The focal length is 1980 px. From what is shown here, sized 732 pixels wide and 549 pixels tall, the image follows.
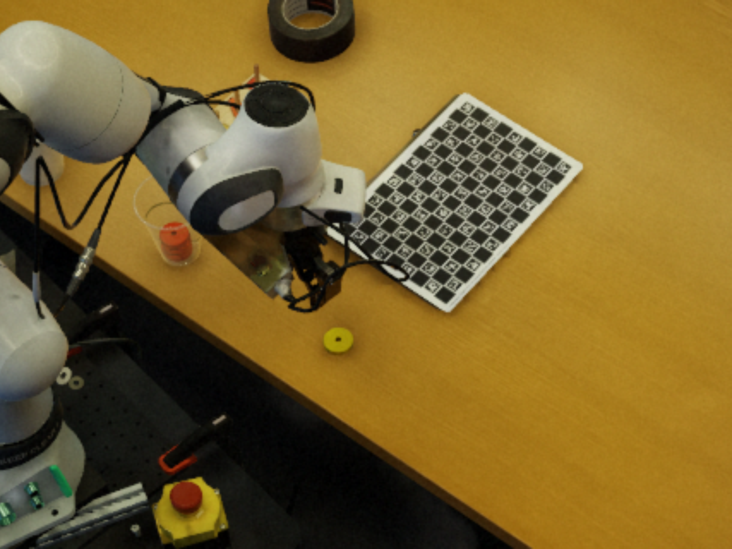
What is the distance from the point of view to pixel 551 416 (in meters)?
2.398

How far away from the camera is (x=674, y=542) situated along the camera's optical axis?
7.510 ft

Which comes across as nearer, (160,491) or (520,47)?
(160,491)

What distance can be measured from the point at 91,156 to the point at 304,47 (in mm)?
825

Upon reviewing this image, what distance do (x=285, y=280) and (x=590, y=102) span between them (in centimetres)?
66.9

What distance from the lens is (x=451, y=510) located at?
3465 mm

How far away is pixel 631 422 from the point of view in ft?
7.832

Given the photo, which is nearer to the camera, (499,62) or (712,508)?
(712,508)

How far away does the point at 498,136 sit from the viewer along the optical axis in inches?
104.06

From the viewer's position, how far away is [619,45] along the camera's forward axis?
275.0 cm

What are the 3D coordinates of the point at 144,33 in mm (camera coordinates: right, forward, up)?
(-313, 2800, 341)

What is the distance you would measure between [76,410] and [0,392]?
428 mm

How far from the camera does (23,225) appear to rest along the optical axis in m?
3.879

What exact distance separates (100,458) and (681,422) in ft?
2.336

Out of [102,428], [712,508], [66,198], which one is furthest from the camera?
[66,198]

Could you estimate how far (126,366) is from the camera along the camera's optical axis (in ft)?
8.304

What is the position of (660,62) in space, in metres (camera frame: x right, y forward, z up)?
(0.408, 2.728, 0.293)
